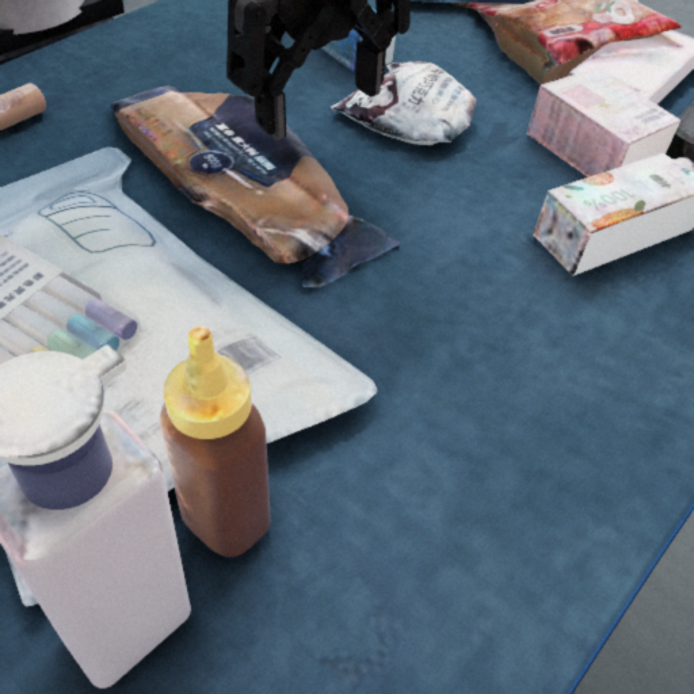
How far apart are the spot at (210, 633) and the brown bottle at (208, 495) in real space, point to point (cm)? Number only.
8.2
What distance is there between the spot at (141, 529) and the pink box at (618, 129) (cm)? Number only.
52.1
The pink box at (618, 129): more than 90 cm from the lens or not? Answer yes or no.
no
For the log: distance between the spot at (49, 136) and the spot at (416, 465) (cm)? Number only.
44.0
